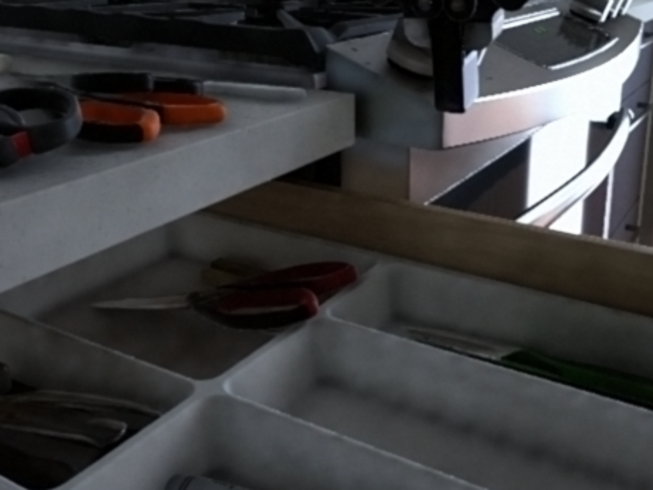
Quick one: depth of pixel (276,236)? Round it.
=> Around 60 centimetres.
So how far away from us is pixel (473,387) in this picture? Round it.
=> Around 42 centimetres.
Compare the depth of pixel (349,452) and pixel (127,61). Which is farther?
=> Pixel (127,61).
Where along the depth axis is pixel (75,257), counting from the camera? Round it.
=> Around 38 centimetres.
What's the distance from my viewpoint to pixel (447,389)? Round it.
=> Around 43 centimetres.
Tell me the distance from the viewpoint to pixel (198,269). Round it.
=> Around 64 centimetres.
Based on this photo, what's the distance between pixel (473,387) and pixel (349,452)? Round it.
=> Around 9 centimetres.
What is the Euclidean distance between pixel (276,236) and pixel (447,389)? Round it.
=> Around 22 centimetres.
